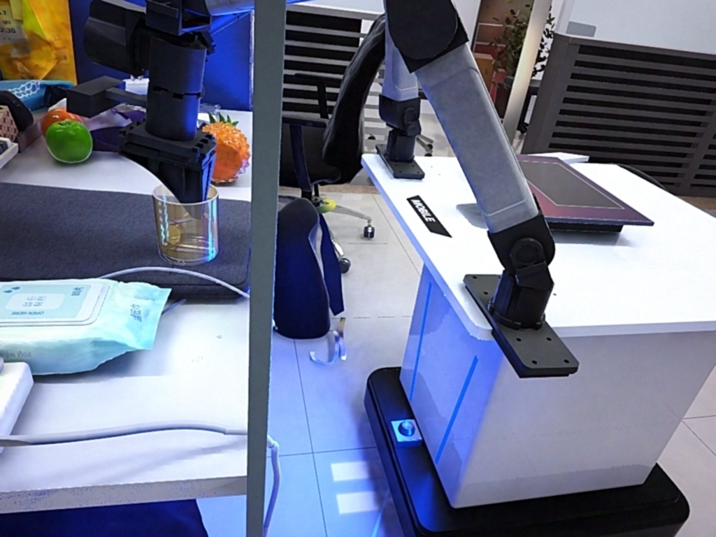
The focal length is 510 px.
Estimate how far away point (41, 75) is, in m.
1.14
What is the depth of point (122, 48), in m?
0.54
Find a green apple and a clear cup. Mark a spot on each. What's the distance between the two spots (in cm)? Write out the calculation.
Green apple: pixel (65, 134), depth ~ 91.8 cm
Clear cup: pixel (184, 245), depth ~ 63.4 cm
Difference in the image plane ~ 37.7 cm
Depth difference = 91.8 - 63.4 = 28.4 cm
Total distance = sqrt(difference in the image plane**2 + depth difference**2) = sqrt(37.7**2 + 28.4**2) = 47.2 cm
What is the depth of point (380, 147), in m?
1.22
